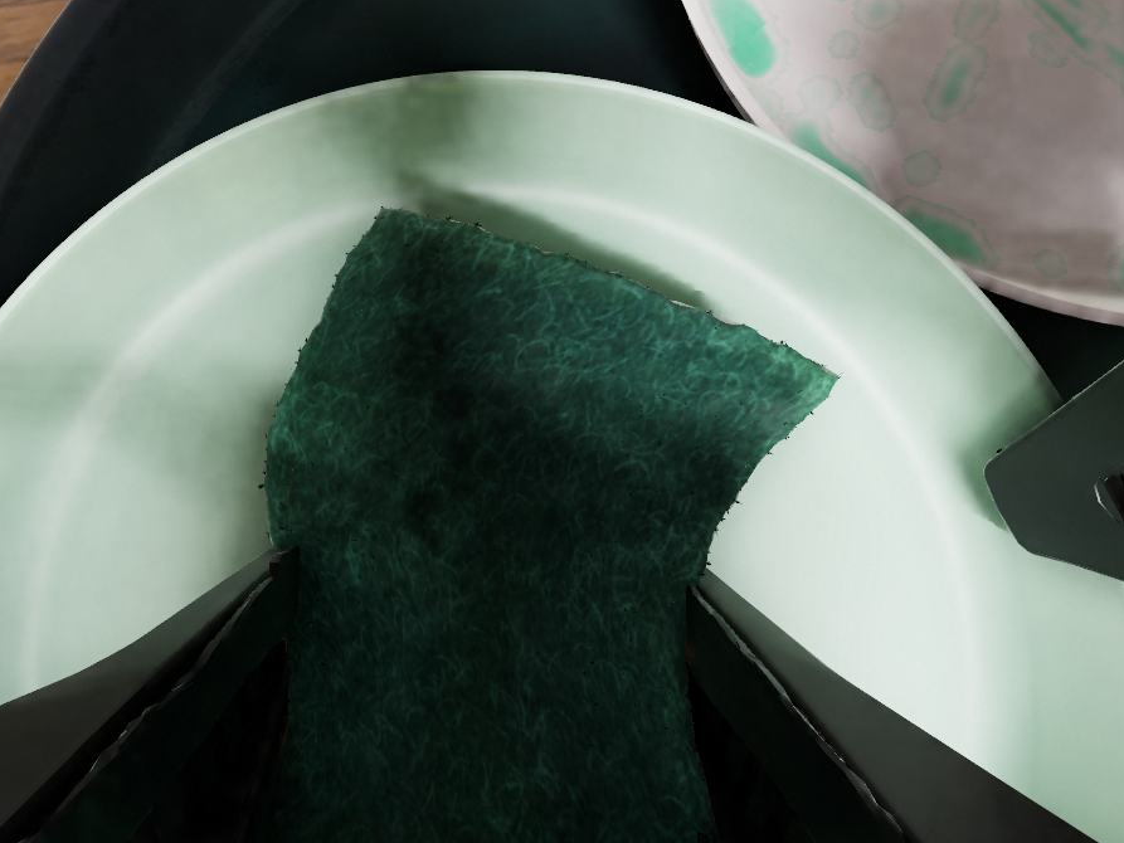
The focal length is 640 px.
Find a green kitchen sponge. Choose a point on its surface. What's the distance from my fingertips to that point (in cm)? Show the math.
Where the fingertips would meet: at (486, 576), depth: about 9.7 cm
Green kitchen sponge: at (492, 721), depth: about 7.9 cm
Ahead = object depth - fingertip depth = 7.9 - 9.7 = -1.8 cm
Right of the fingertips: about 0.1 cm
Down from the fingertips: about 1.3 cm
Straight-line distance = sqrt(ahead^2 + right^2 + down^2) = sqrt((-1.8)^2 + 0.1^2 + 1.3^2) = 2.2 cm
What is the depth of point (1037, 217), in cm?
12.0
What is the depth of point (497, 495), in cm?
8.3
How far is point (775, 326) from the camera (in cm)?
11.6
